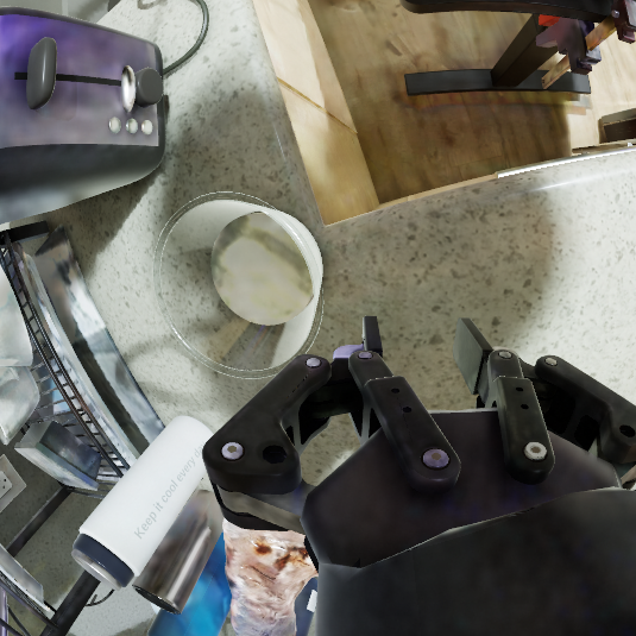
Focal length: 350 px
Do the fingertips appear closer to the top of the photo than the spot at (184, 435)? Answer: yes
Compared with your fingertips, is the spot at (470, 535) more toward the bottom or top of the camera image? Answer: bottom
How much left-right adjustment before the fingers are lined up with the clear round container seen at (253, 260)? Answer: left: 11.2 cm
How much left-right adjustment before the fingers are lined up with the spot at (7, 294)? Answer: left: 39.1 cm
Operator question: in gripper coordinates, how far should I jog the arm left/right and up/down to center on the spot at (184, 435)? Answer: left: 22.3 cm / down: 19.0 cm
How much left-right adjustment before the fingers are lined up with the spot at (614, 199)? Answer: right: 18.1 cm
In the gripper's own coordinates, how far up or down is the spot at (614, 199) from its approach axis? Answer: up: 7.6 cm
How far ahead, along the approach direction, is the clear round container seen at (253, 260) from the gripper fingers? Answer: 11.0 cm
